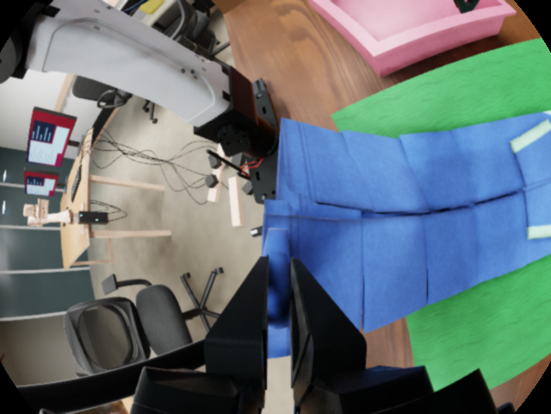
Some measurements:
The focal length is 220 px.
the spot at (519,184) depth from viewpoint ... 0.131 m.
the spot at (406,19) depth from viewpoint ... 0.253 m.
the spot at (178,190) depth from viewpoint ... 1.620 m.
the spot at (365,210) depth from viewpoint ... 0.149 m.
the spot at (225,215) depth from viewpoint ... 1.368 m.
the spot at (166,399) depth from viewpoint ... 0.022 m.
